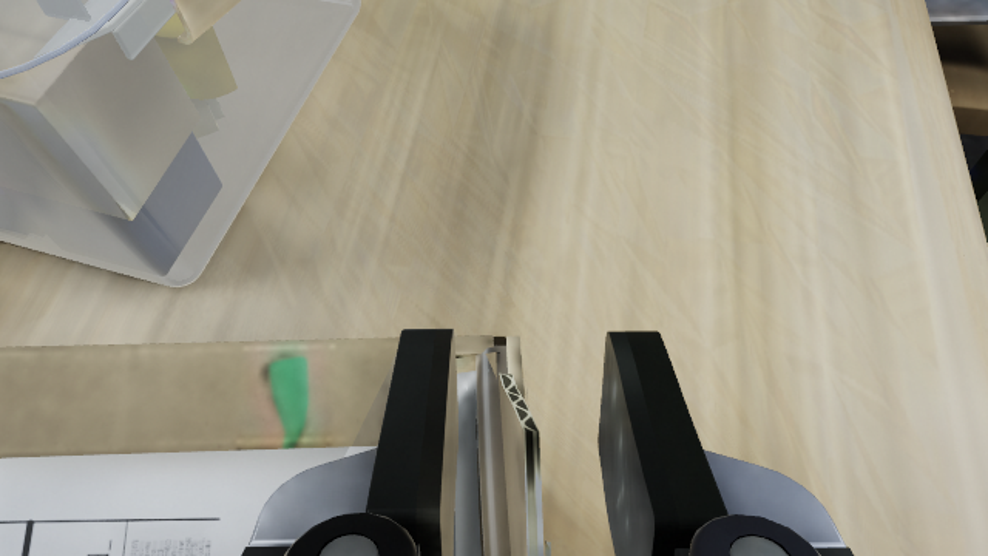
[INFO] the surface at [14, 298] left or right of hand: Left.
[INFO] distance, fingertips to the surface at [392, 61]: 29 cm.
[INFO] the surface at [14, 298] depth along approach from fingertips: 17 cm.
